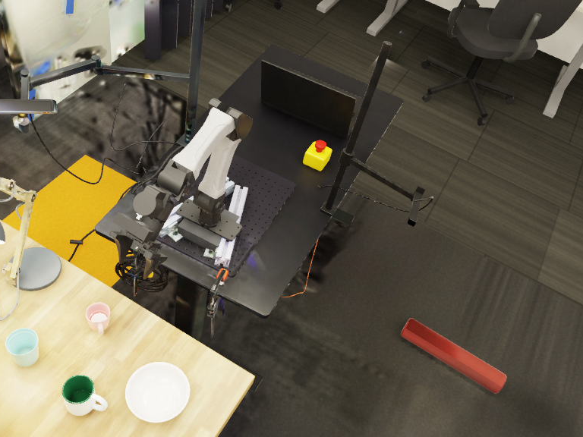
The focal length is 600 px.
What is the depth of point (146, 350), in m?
1.59
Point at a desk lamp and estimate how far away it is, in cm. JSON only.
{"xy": [26, 265], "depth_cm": 167.6}
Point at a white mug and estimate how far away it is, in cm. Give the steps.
Location: (83, 391)
Opposite edges: (72, 376), (90, 411)
Size in the image = √((90 - 72)² + (411 - 376)²) = 39 px
True size ≈ 10.0 cm
Depth = focal length × true size / size in the image = 600 × 10.0 / 39 = 153.8 cm
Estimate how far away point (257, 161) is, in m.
2.11
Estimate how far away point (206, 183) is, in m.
1.68
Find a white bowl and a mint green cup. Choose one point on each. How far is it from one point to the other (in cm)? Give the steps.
White bowl: pixel (159, 395), depth ≈ 151.2 cm
Mint green cup: pixel (23, 349), depth ≈ 153.1 cm
Gap across the image ≈ 36.9 cm
Depth gap = 153.1 - 151.2 = 1.9 cm
Straight-line distance = √(gap across the image² + depth gap²) = √(36.9² + 1.9²) = 36.9 cm
